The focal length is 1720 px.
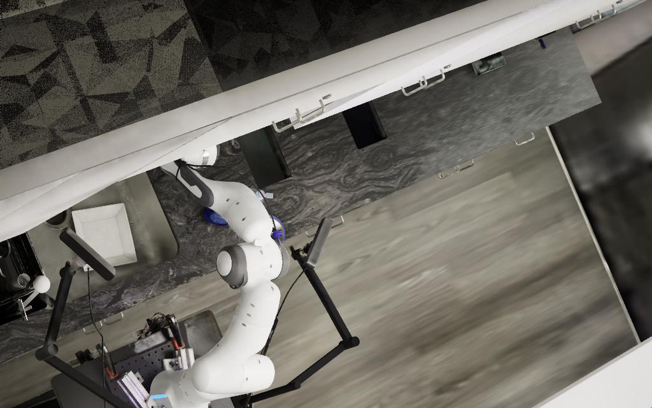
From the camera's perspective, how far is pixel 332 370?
652.3 centimetres

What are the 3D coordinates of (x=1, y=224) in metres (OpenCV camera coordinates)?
(-0.717, 0.046, 3.806)

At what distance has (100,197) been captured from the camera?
17.254 feet

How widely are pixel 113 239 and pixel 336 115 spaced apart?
92.1 centimetres

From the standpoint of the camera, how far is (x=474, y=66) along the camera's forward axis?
6134 millimetres

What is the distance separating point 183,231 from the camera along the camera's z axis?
5.228m

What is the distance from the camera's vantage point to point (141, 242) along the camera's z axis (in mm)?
5294

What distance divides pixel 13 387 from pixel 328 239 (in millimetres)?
1492

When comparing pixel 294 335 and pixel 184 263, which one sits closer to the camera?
pixel 184 263

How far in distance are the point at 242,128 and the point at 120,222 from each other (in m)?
1.322

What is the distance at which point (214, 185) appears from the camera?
4.756 m

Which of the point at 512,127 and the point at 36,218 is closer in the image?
the point at 36,218

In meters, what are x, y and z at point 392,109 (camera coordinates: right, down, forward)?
(0.226, -0.320, 5.864)

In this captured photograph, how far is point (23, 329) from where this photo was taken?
482.2cm

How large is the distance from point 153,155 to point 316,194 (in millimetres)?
1889

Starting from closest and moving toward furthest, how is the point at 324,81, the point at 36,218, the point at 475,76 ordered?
the point at 324,81, the point at 36,218, the point at 475,76

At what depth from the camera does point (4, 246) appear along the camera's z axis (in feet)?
15.405

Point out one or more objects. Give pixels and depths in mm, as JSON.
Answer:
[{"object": "cup", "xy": [17, 284], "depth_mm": 4695}]
